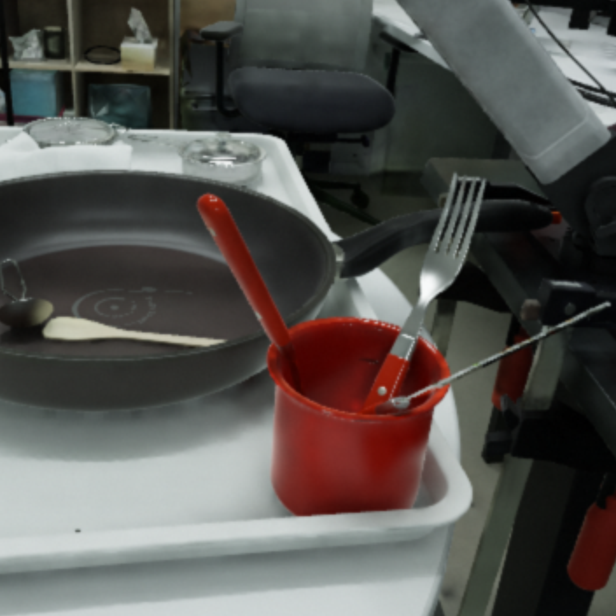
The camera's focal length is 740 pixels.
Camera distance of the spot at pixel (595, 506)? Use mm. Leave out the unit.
549
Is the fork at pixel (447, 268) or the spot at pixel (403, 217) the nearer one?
fork at pixel (447, 268)
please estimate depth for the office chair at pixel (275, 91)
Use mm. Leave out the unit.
2183
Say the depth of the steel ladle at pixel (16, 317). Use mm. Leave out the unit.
493
